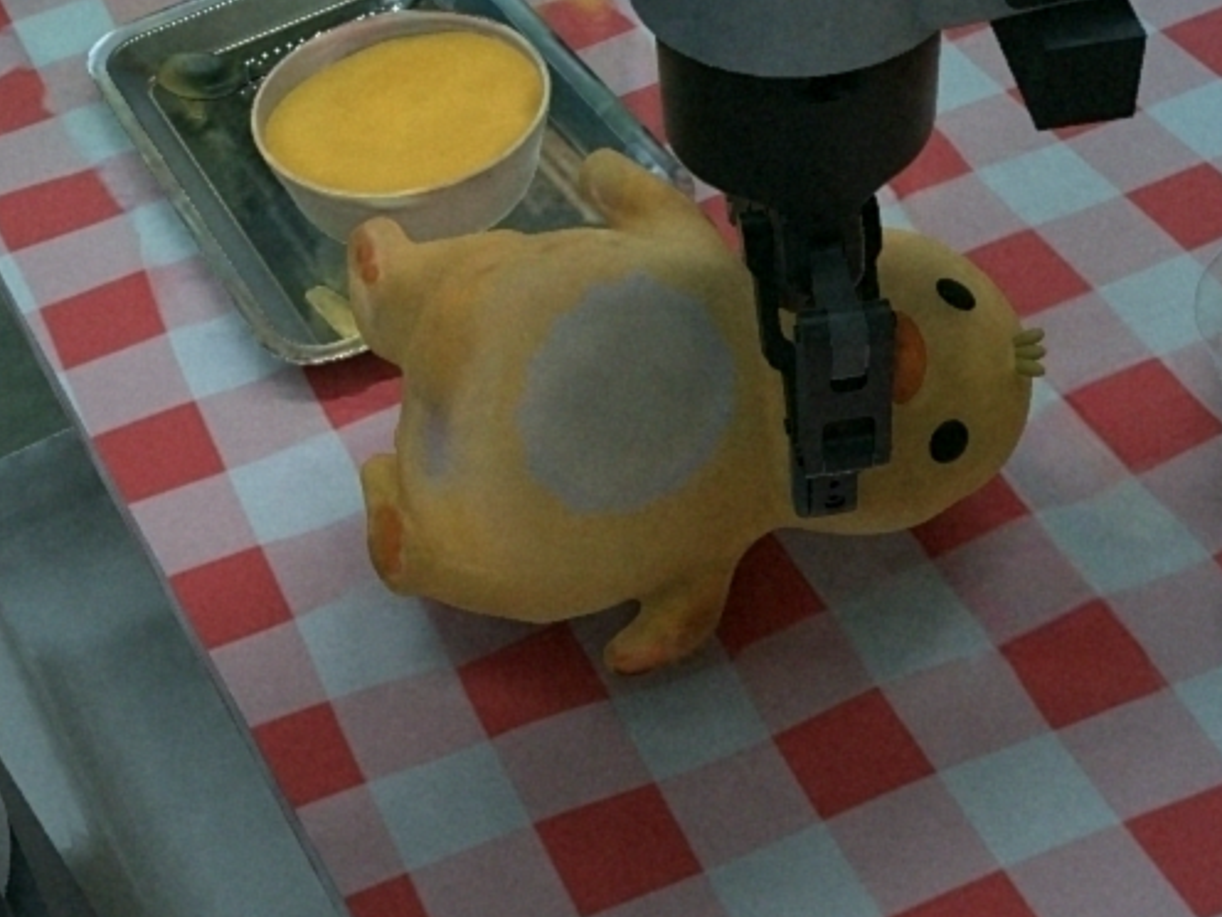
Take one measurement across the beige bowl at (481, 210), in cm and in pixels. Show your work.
Actual span ≈ 11.6 cm
Edges: (251, 126), (543, 126)
Span in the image = 543 − 251 = 292 px
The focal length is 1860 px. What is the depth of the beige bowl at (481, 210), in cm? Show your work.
Distance = focal length × actual span ÷ span in the image = 1860 × 11.6 ÷ 292 = 73.9 cm
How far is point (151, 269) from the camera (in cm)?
76.1
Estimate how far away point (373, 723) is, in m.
0.61
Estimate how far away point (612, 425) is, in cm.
53.7
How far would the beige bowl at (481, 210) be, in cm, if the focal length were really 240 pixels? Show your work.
Distance = focal length × actual span ÷ span in the image = 240 × 11.6 ÷ 292 = 9.5 cm
